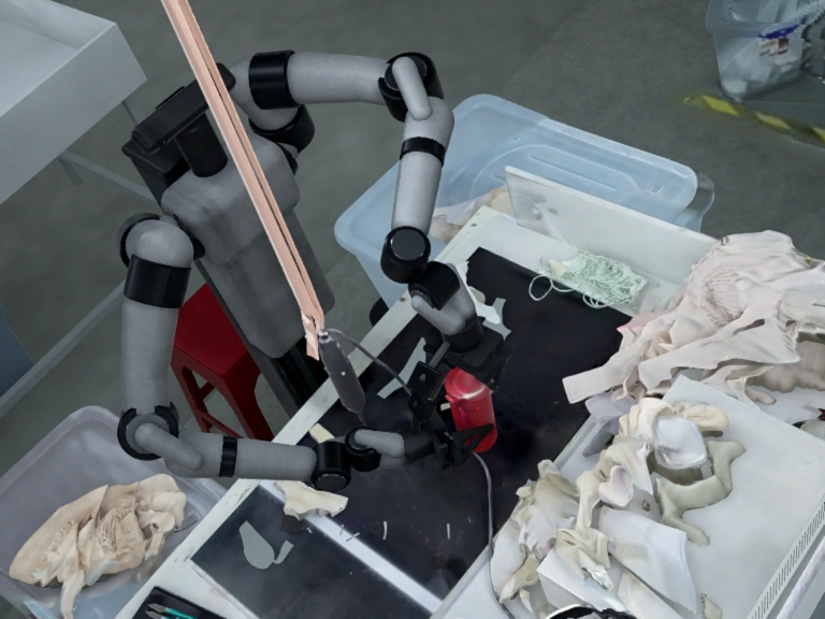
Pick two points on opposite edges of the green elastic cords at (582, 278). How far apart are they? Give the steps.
Actual size: about 19.7 cm
Opposite edges: (539, 272), (643, 287)
Size in pixels = sqrt((643 - 539)^2 + (287 - 272)^2) = 105 px
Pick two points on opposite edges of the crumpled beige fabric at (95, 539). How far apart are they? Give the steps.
Actual size: about 31.7 cm
Opposite edges: (35, 586), (174, 480)
Size in pixels = sqrt((174 - 35)^2 + (586 - 480)^2) = 175 px
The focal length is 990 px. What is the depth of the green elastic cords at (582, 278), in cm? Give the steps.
Depth = focal length * actual size / size in pixels = 990 * 19.7 / 105 = 185.7 cm
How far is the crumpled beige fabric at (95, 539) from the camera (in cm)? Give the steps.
Depth = focal length * actual size / size in pixels = 990 * 31.7 / 175 = 179.3 cm
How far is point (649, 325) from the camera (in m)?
1.701
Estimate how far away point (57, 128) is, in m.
2.564
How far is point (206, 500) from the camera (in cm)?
193.6
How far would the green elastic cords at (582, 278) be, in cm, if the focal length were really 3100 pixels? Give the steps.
Depth = focal length * actual size / size in pixels = 3100 * 19.7 / 105 = 581.6 cm
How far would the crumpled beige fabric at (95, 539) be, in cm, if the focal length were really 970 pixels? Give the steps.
Depth = focal length * actual size / size in pixels = 970 * 31.7 / 175 = 175.7 cm
